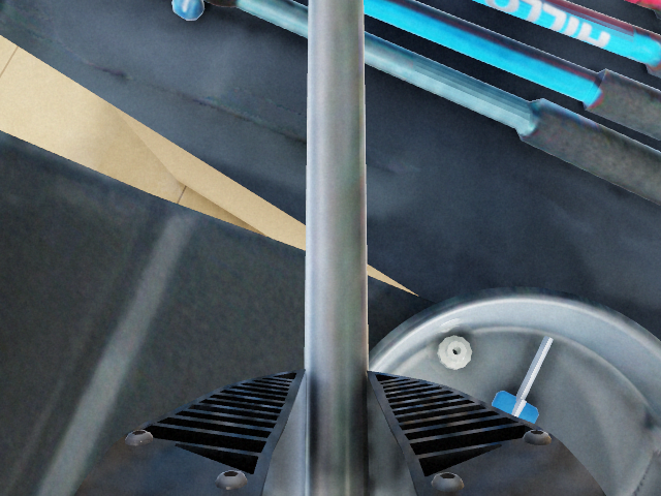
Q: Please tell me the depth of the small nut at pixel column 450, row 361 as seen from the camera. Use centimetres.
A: 30.4
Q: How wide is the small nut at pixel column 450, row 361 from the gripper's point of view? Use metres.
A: 0.014
